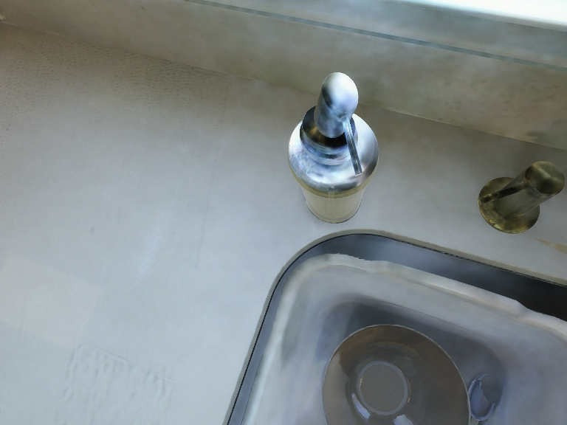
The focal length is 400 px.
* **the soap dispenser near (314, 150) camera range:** 262 millimetres
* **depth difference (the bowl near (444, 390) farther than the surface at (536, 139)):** 105 millimetres
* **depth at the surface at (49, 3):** 441 millimetres
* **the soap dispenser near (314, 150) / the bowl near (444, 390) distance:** 383 millimetres
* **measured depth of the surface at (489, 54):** 304 millimetres
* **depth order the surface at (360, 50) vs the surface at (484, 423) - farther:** The surface at (484, 423)
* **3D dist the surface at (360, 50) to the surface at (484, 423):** 482 millimetres
